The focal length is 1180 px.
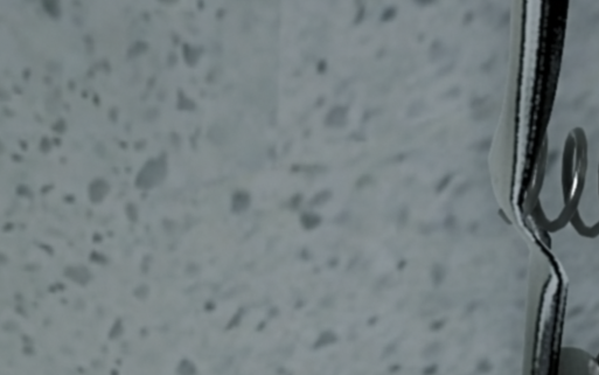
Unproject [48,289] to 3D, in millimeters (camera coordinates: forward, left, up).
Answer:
(226, 48, -19)

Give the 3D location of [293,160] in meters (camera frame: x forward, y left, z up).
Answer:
(0.215, 0.001, 0.005)

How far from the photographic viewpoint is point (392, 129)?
8.37 inches

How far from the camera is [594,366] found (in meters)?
0.158

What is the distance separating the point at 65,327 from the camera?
0.749 ft

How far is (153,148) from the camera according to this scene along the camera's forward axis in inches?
8.47

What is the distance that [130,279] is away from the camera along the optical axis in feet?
0.736

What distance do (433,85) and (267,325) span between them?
2.21 inches

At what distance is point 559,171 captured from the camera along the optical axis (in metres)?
0.214

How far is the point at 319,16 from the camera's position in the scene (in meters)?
0.206

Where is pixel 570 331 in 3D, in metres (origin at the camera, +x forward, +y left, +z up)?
(0.226, -0.052, -0.028)

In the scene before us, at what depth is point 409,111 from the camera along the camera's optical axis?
0.211m

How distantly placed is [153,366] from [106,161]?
0.042 meters

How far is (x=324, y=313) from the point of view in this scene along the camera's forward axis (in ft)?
0.741
